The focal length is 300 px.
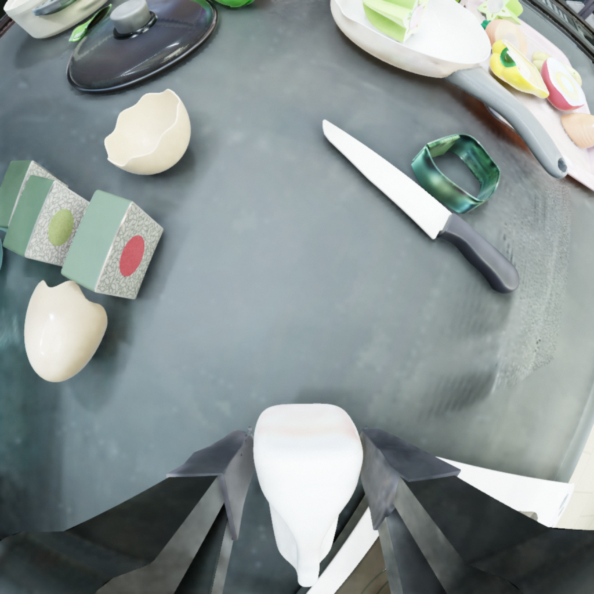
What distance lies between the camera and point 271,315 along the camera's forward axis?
0.445 ft

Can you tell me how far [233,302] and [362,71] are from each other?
161 millimetres

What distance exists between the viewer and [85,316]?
4.04 inches

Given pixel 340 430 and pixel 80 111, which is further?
pixel 80 111

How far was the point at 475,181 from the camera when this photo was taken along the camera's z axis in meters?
0.149

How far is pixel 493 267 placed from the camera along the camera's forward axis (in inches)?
5.26

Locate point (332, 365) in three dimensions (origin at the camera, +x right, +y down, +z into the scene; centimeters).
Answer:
(1.6, 3.1, 13.6)

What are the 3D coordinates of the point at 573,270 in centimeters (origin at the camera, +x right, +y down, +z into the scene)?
(19.7, -1.9, 15.1)

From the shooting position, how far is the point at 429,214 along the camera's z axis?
138 mm

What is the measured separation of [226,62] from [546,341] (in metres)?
0.267

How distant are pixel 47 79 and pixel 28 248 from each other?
179 millimetres

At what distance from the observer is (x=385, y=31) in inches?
5.91

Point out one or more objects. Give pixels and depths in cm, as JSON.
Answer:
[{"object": "toy paring knife", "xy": [508, 282], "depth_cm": 13.3}, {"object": "half egg shell", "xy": [167, 130], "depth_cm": 10.4}, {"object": "green sushi slice", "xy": [102, 250], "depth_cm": 9.6}]

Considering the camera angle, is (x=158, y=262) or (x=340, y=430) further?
(x=158, y=262)

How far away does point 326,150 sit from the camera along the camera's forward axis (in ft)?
0.472

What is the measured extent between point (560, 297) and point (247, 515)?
231mm

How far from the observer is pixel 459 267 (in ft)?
0.472
